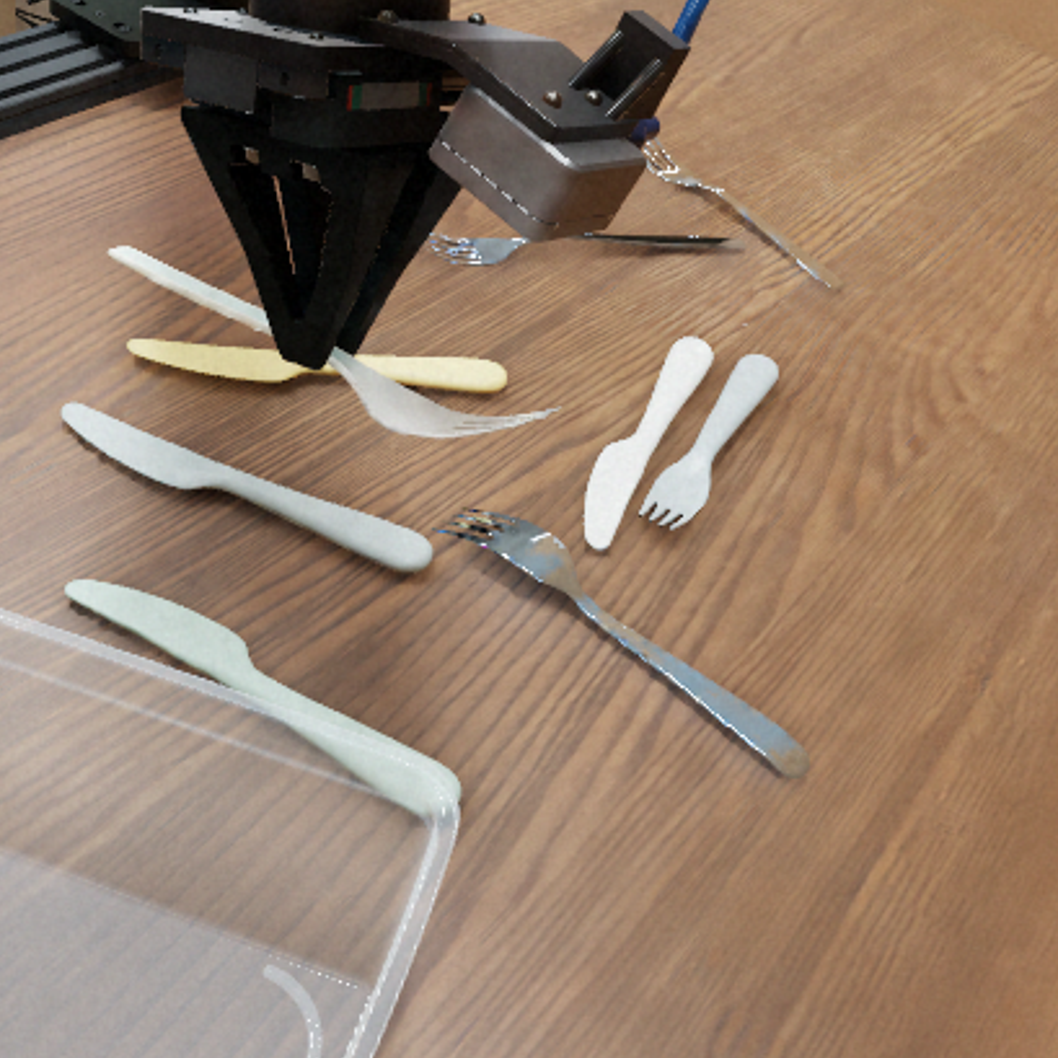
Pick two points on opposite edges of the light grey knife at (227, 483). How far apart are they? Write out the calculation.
Actual size ~ 16.7 cm
Opposite edges: (67, 423), (430, 561)
Size in pixels = sqrt((430 - 67)**2 + (561 - 423)**2) = 388 px
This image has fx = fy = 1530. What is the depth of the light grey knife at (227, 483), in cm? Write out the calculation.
Depth = focal length * actual size / size in pixels = 1530 * 16.7 / 388 = 65.9 cm
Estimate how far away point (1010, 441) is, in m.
0.81
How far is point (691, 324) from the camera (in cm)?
82.7
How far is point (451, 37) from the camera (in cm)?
39.9
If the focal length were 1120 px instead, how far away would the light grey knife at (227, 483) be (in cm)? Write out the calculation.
Depth = focal length * actual size / size in pixels = 1120 * 16.7 / 388 = 48.2 cm
